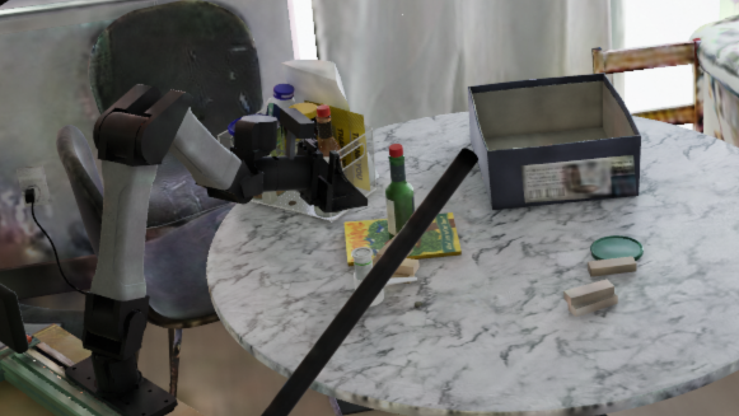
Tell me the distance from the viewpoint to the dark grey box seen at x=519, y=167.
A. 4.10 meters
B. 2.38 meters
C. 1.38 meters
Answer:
B.
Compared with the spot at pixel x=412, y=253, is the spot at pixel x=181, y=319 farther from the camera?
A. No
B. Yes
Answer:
B.
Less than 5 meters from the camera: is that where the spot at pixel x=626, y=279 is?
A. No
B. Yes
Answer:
B.
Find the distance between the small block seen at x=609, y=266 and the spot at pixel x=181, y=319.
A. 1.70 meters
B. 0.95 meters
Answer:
B.
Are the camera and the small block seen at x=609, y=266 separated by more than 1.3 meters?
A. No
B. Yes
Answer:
B.
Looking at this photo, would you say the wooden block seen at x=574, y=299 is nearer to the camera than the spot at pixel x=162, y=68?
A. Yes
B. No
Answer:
A.
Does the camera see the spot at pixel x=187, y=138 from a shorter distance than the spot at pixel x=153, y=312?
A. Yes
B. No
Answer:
A.
